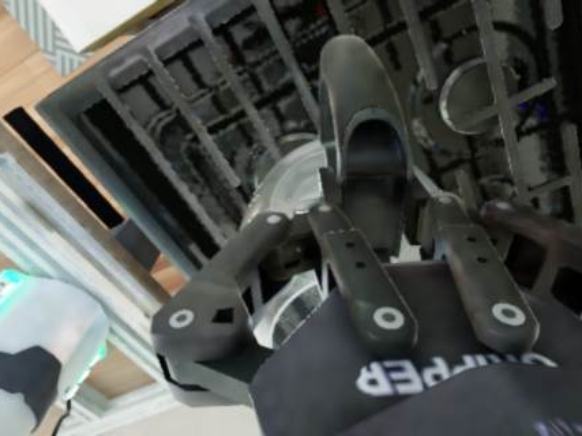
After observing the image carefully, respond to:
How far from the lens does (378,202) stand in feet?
0.465

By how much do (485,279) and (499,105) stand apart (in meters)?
0.291

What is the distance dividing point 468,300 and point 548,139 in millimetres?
410

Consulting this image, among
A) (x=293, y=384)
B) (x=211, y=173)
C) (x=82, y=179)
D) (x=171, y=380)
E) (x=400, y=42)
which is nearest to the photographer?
(x=293, y=384)

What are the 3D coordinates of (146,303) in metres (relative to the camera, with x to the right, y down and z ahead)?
(-0.222, 0.132, 0.544)

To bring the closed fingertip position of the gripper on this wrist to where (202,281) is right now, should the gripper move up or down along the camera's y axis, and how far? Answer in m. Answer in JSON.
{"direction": "down", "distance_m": 0.032}

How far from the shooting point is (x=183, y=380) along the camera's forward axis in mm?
85

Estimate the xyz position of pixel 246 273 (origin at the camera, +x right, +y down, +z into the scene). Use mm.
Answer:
(-13, 16, 99)

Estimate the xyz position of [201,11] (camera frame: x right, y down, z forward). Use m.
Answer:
(-0.071, -0.164, 0.278)

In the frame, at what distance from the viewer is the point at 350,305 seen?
7.8 centimetres

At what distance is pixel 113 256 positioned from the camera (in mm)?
515

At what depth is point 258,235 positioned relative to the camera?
0.367 feet

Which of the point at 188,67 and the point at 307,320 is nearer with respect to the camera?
the point at 307,320

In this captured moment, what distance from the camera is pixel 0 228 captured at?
0.448 m

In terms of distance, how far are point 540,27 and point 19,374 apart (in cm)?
64.6

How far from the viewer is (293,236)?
119 mm

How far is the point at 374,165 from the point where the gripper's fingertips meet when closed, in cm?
3.3

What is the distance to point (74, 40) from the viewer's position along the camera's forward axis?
323 millimetres

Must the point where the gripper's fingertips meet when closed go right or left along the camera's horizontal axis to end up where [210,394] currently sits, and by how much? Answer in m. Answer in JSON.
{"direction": "left", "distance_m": 0.054}

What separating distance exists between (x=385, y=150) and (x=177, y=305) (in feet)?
0.314

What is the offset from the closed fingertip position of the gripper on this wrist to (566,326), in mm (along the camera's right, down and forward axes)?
(28, 40, -92)

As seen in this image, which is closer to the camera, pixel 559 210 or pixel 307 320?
pixel 307 320

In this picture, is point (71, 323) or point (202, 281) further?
point (71, 323)

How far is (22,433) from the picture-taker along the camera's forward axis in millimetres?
379

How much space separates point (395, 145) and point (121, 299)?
1.594 ft

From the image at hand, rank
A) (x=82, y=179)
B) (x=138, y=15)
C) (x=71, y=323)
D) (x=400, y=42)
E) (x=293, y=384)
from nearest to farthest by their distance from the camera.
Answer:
(x=293, y=384)
(x=138, y=15)
(x=400, y=42)
(x=71, y=323)
(x=82, y=179)

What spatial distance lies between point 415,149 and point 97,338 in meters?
0.499
